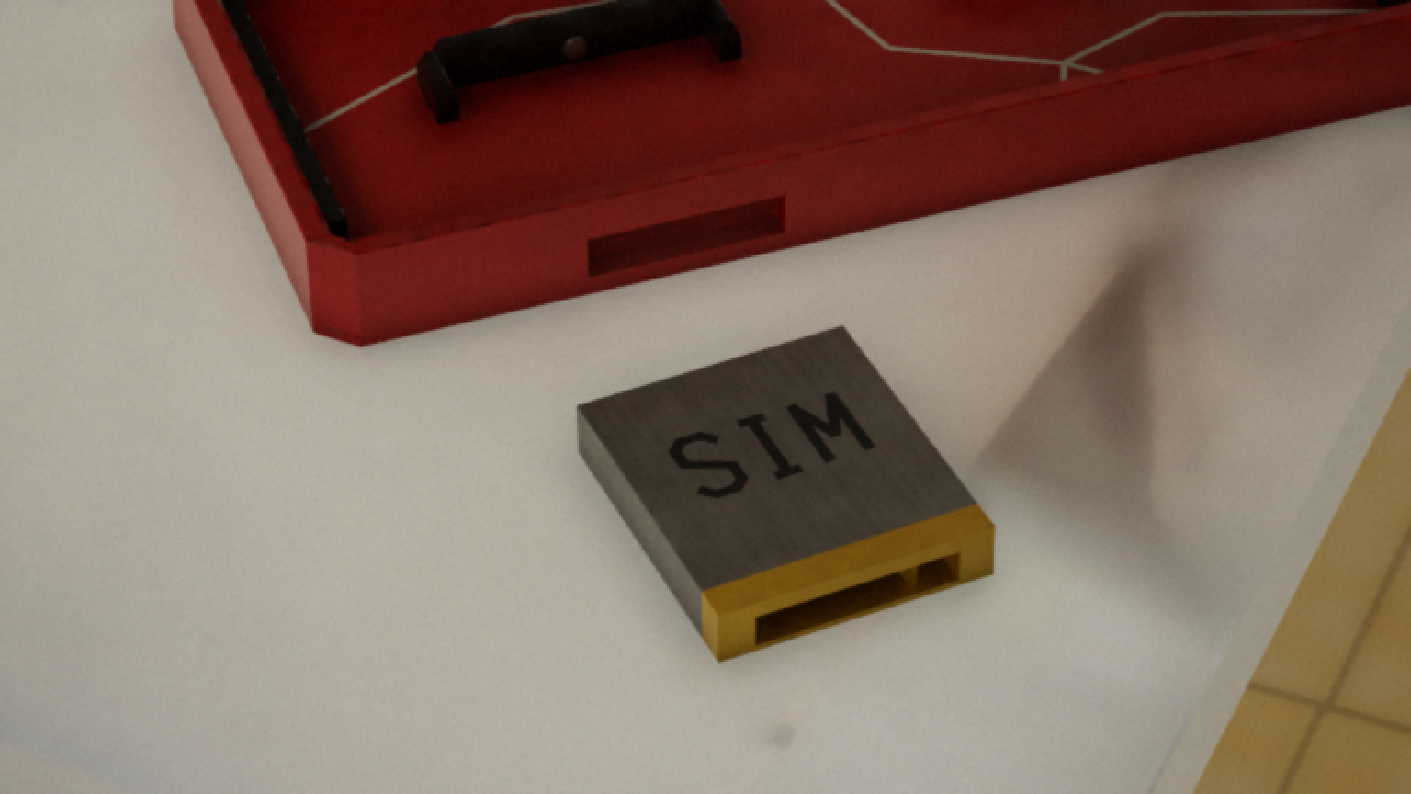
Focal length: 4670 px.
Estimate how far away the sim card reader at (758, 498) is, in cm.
58.8
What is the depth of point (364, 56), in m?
0.667
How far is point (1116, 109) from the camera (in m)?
0.639
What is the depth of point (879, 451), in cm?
59.0
